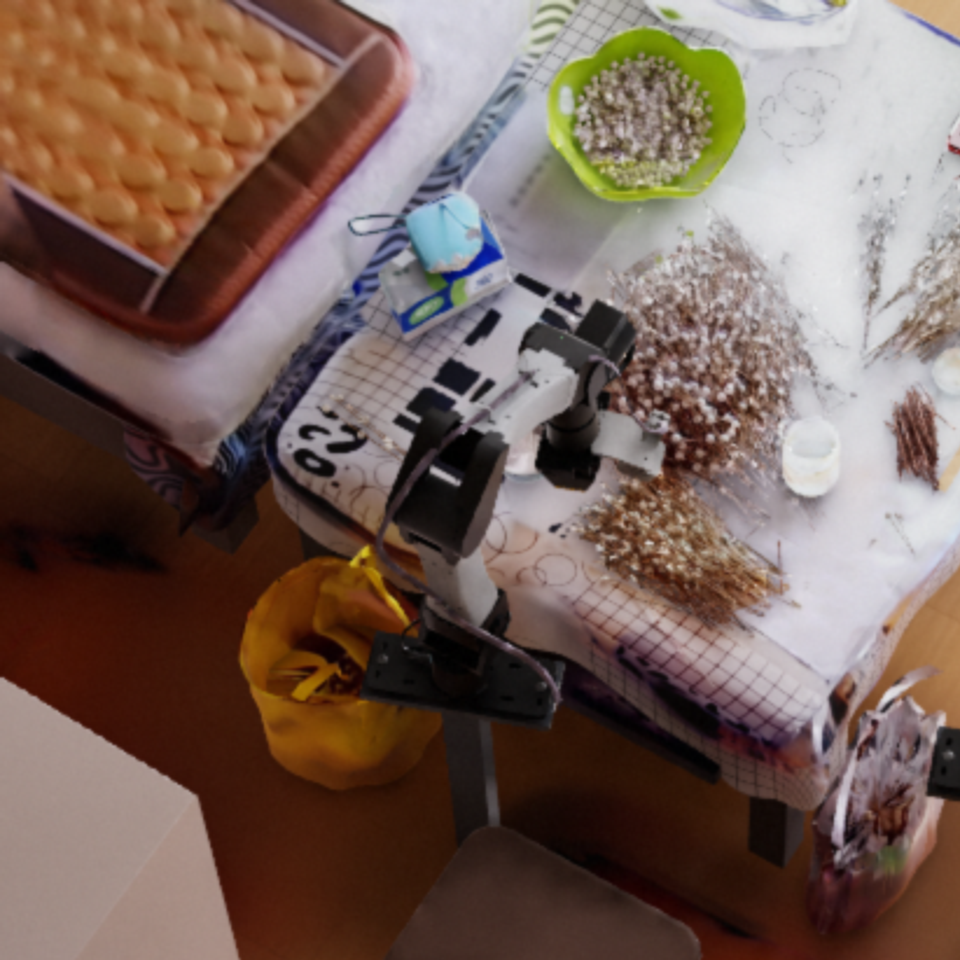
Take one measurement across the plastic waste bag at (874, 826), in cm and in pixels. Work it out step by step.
True size ≈ 28.7 cm
Endpoints: (823, 934), (929, 715)
Size in the image = √((929 - 823)² + (934 - 715)²) = 243 px
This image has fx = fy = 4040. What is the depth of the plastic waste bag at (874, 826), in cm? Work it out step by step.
Distance from the camera = focal length · true size / size in the image = 4040 · 28.7 / 243 = 477.2 cm
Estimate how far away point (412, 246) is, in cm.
454.7
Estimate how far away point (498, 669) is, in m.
4.376
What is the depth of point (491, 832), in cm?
448.1
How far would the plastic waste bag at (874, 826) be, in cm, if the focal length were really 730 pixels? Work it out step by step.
Distance from the camera = focal length · true size / size in the image = 730 · 28.7 / 243 = 86.2 cm
